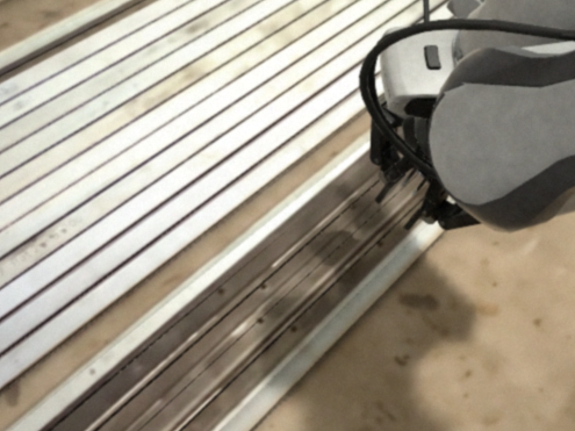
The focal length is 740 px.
Operator: How far is the whitish slat at <126, 70> from me, looking through this camera?
Options: 776 millimeters | 521 millimeters
Robot: 776 millimeters
Operator: How far is the spot at <66, 22> from me, looking through this camera?
Options: 798 millimeters | 1630 millimeters | 1141 millimeters | 559 millimeters
Robot: 798 millimeters
Operator: How far is the spot at <150, 92> from me, looking through this camera?
Options: 1307 millimeters | 769 millimeters
Robot: 769 millimeters
Operator: How far is the spot at <376, 74> from me, looking through this camera?
Options: 352 millimeters | 554 millimeters | 1369 millimeters | 871 millimeters
Robot: 871 millimeters
Operator: How far is the spot at <385, 411> from me, looking through this camera?
Options: 679 millimeters | 401 millimeters
Robot: 679 millimeters
Operator: How far is the spot at <417, 400> from me, looking through this camera?
Options: 491 millimeters | 976 millimeters | 692 millimeters | 1375 millimeters
Robot: 692 millimeters
Operator: Is the spot at <1, 210> in excess of 300 millimeters from the lens?
Options: No | Yes
Robot: Yes
